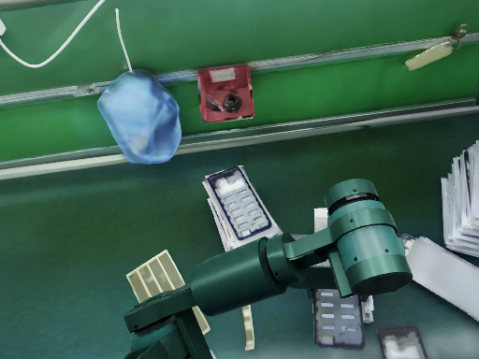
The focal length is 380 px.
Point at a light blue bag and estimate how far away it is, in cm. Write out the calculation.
Position in the image: (143, 109)
Edge pixels: (121, 74), (166, 160)
Apparent span = sqrt((166 - 121)^2 + (160 - 74)^2) = 97 px
True span ≈ 21.2 cm
Depth = focal length * true span / apparent span = 380 * 21.2 / 97 = 83.1 cm
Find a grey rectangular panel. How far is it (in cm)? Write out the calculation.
Position in the image: (237, 204)
Edge pixels: (222, 210), (255, 194)
Apparent span = sqrt((255 - 222)^2 + (210 - 194)^2) = 37 px
True span ≈ 7.6 cm
Depth = focal length * true span / apparent span = 380 * 7.6 / 37 = 78.1 cm
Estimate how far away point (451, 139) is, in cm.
96.8
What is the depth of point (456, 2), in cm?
76.6
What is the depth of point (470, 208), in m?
0.728
